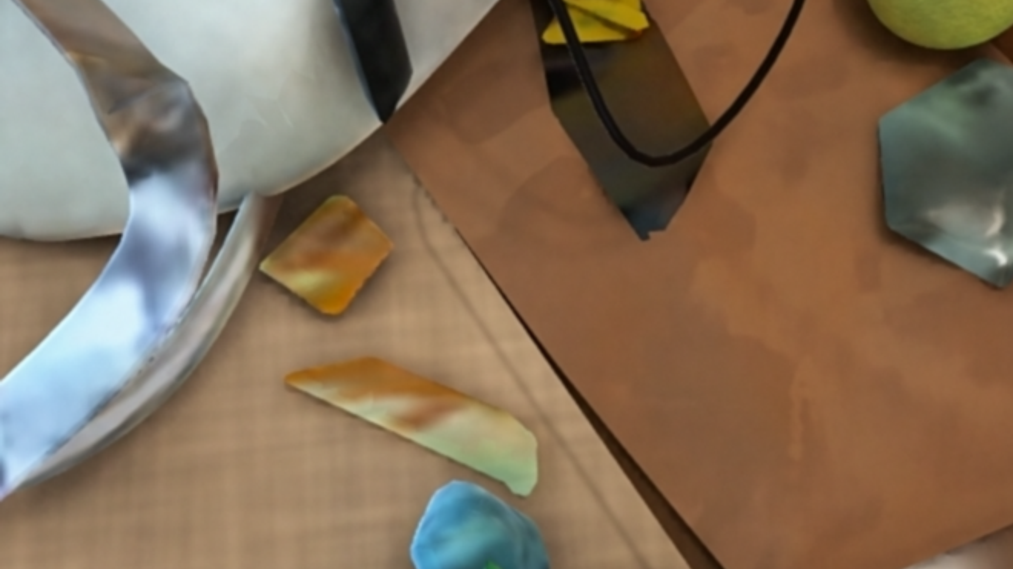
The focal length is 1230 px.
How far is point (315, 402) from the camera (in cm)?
39.9
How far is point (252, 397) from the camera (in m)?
0.400
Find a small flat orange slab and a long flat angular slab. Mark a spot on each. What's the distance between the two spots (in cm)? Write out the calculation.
Small flat orange slab: at (350, 256), depth ≈ 41.0 cm
Long flat angular slab: at (476, 425), depth ≈ 39.1 cm
Offset in the image plane ≈ 6.9 cm
Depth offset = 41.0 − 39.1 = 1.9 cm
Total distance = √(offset in the image plane² + depth offset²) = √(6.9² + 1.9²) = 7.2 cm
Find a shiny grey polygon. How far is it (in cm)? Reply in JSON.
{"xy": [1001, 163], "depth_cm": 42.5}
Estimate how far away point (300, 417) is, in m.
0.397
